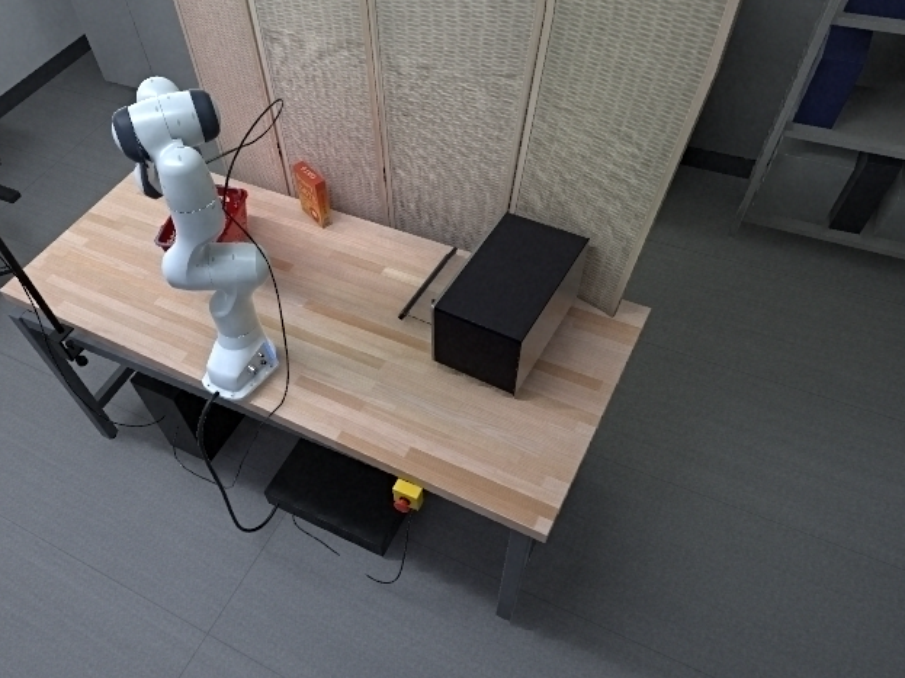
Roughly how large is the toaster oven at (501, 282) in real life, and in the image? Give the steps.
Actual size ≈ 44.2 cm
Edge pixels: (449, 367), (540, 222)
Size in pixels = √((540 − 449)² + (367 − 222)²) = 171 px
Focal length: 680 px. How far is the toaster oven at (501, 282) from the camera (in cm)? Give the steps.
Depth = focal length × actual size / size in pixels = 680 × 44.2 / 171 = 175.8 cm
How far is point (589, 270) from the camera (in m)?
1.816
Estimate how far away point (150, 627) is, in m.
2.293
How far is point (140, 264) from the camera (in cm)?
216.1
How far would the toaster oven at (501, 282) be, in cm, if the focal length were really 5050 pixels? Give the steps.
Depth = focal length × actual size / size in pixels = 5050 × 44.2 / 171 = 1305.3 cm
